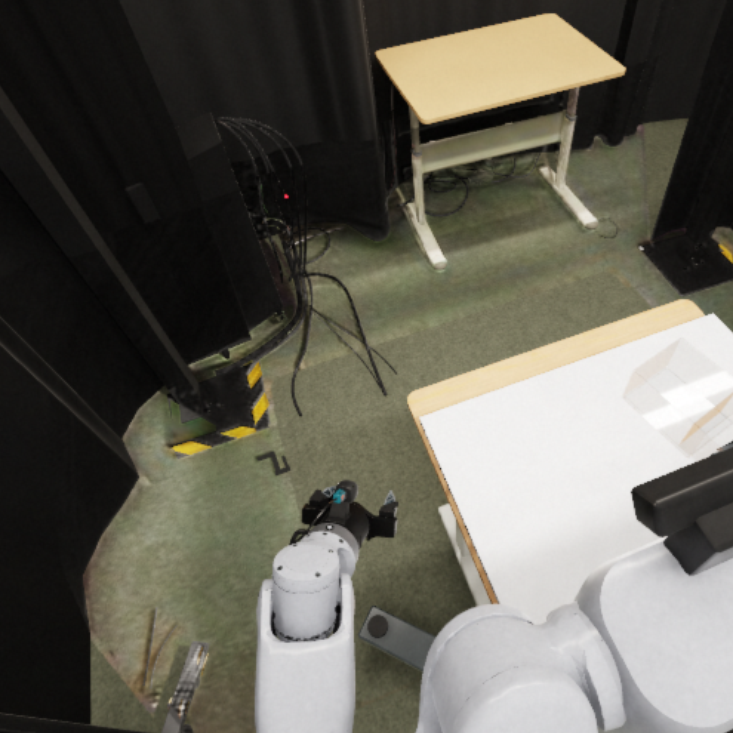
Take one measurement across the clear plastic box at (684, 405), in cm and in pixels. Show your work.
True span ≈ 18.8 cm
Edge pixels: (660, 433), (719, 366)
Span in the image = √((719 - 660)² + (433 - 366)²) = 89 px
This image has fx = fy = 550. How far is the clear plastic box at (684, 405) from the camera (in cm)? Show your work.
Depth = focal length · true span / span in the image = 550 · 18.8 / 89 = 116.2 cm
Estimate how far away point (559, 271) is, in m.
2.48
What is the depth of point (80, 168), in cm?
150.4
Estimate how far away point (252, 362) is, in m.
2.25
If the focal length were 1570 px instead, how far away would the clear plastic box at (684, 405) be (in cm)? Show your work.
Depth = focal length · true span / span in the image = 1570 · 18.8 / 89 = 331.6 cm
